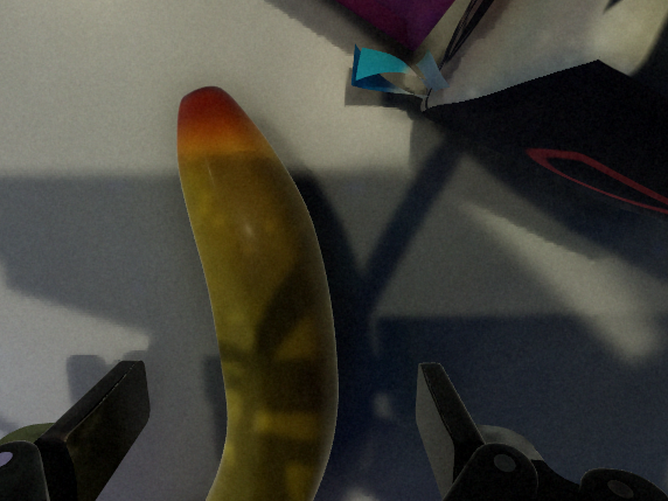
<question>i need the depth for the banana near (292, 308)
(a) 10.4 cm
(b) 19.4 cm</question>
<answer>a</answer>
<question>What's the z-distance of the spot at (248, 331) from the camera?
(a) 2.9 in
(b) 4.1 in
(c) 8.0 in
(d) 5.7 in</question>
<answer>b</answer>
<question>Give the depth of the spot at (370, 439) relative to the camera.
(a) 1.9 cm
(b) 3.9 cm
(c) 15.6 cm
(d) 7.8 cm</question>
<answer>c</answer>
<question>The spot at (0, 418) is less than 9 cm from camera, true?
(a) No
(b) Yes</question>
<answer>a</answer>
